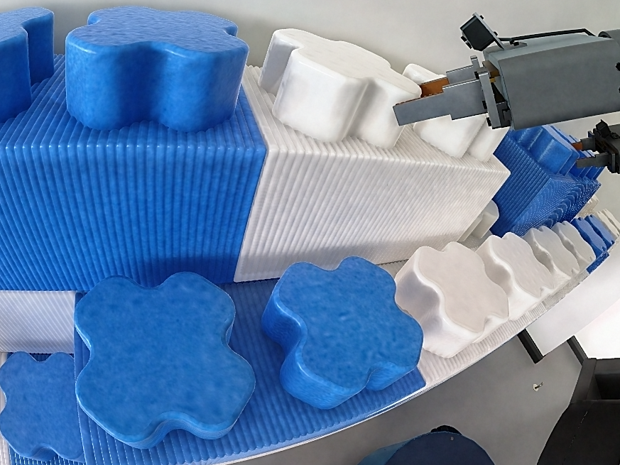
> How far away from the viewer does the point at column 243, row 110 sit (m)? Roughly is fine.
0.22 m
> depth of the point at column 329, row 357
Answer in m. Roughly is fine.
0.22 m
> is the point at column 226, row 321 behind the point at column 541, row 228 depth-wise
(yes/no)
No
